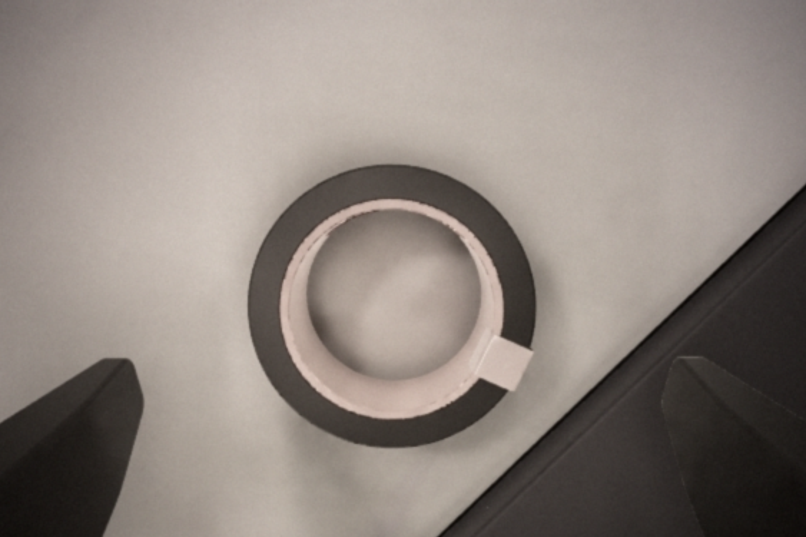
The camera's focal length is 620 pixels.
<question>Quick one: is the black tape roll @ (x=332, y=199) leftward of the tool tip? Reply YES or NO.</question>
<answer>YES.</answer>
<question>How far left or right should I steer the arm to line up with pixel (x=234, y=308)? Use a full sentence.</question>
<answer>Seen from the wrist camera, pixel (x=234, y=308) is offset from the fingertips by 37 millimetres left.</answer>
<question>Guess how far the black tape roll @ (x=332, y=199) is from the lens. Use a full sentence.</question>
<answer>The camera sees the black tape roll @ (x=332, y=199) at a depth of 112 millimetres.</answer>
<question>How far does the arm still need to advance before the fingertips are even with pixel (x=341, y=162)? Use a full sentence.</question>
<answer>Ignoring sideways offset, pixel (x=341, y=162) is ahead of the fingertips along the gripper's axis by 48 millimetres.</answer>
